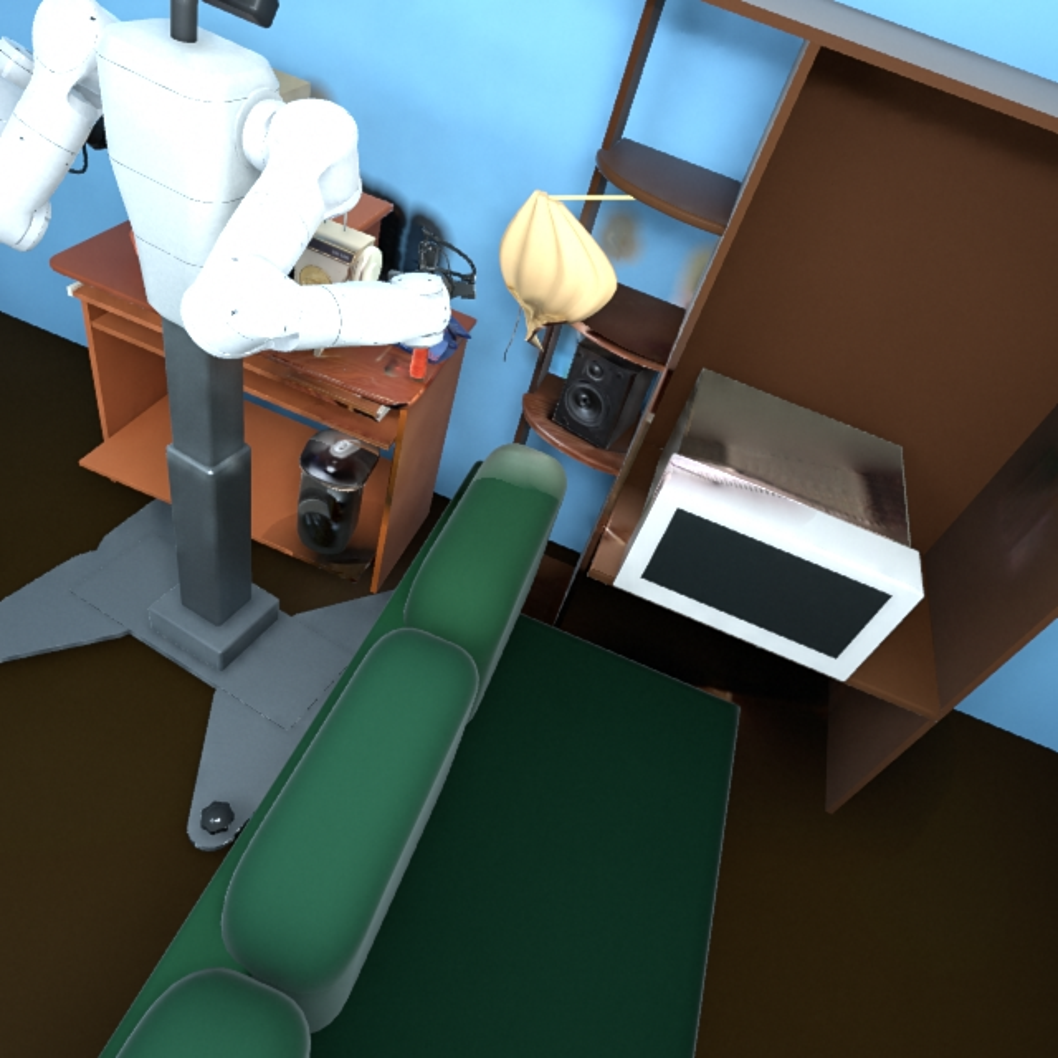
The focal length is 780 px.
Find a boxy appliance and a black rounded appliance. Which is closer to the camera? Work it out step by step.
Boxy appliance: pixel (805, 500), depth ≈ 160.6 cm
Black rounded appliance: pixel (339, 473), depth ≈ 184.0 cm
Comparison: 160.6 < 184.0
Answer: boxy appliance
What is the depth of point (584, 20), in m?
1.591
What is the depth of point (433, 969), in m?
1.203
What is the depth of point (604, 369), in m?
1.718
